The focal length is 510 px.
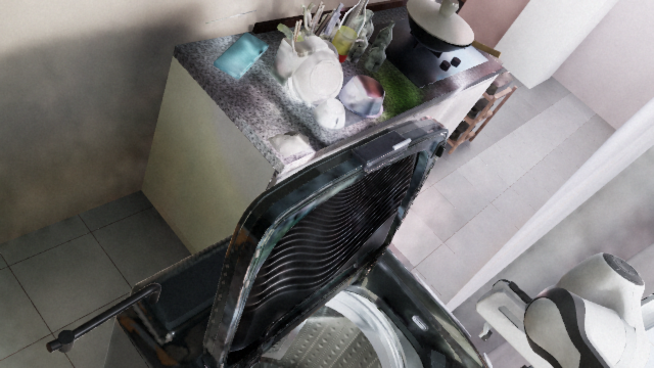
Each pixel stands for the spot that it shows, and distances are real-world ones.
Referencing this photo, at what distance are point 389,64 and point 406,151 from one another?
1.38m

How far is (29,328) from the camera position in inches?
66.67

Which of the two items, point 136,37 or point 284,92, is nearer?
point 136,37

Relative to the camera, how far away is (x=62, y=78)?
1.47 m

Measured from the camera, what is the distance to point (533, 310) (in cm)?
73.6

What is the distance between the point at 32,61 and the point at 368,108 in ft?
3.46

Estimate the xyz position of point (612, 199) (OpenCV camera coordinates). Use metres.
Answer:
(0.758, 0.042, 1.359)

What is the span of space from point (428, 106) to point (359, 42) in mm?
432

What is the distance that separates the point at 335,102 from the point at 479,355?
3.029 ft

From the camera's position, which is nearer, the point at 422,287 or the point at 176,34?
the point at 422,287

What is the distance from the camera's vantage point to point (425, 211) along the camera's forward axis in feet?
9.49

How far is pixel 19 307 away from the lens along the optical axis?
1.72m

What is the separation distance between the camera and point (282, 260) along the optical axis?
2.604 feet

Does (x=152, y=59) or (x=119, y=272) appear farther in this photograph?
(x=119, y=272)

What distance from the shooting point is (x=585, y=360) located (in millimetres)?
651

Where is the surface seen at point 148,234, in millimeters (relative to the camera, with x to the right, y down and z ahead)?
(-730, 207, 2094)

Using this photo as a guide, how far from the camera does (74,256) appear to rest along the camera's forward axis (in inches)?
75.27
